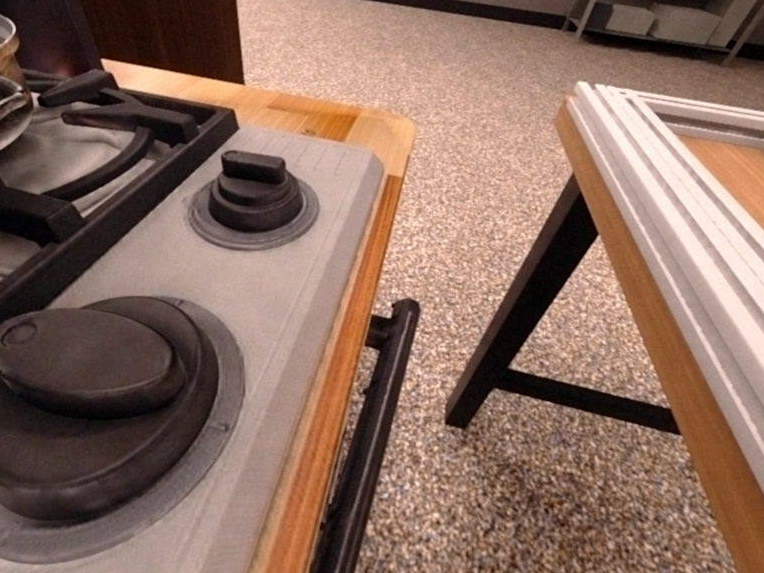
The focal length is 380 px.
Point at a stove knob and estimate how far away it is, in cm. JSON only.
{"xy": [146, 393], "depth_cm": 7.2}
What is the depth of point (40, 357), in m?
0.074
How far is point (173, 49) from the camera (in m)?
0.620
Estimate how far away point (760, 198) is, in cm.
21.8
